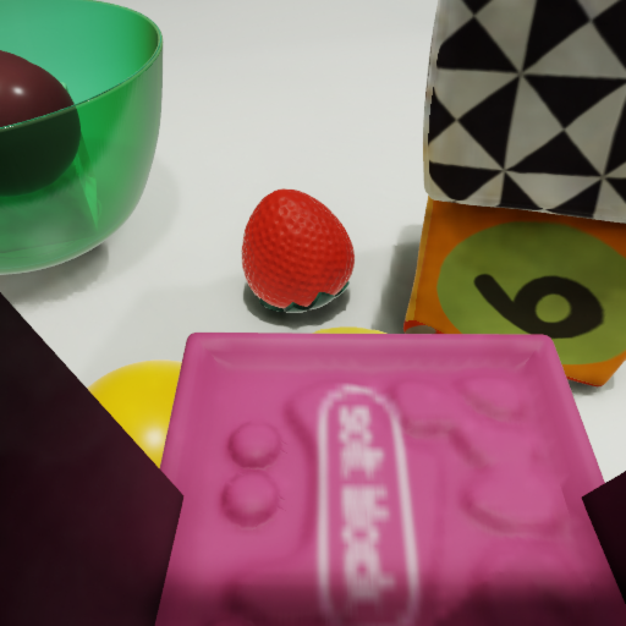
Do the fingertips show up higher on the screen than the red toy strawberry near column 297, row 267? No.
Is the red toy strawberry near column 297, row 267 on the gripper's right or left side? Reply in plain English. Left, judging by the image.
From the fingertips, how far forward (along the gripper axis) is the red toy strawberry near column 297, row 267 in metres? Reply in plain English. About 0.15 m, forward only.
